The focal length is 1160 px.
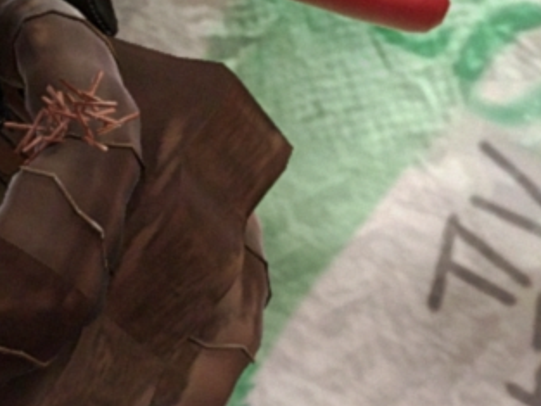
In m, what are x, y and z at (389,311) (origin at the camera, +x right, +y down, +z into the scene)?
(0.036, 0.033, 0.354)

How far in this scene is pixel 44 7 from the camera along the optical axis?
0.224 meters

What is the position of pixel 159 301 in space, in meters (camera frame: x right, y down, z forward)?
(-0.021, 0.019, 0.221)

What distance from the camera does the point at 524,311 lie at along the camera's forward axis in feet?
1.177

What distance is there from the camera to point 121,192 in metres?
0.212

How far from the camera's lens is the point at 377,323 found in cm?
35.3

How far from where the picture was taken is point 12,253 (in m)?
0.195

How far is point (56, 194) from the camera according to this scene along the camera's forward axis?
199 millimetres

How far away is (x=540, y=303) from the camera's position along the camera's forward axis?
0.360m

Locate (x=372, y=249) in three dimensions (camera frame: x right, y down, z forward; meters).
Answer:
(0.031, 0.014, 0.359)

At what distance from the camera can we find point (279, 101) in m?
0.369

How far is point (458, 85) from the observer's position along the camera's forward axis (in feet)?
1.233
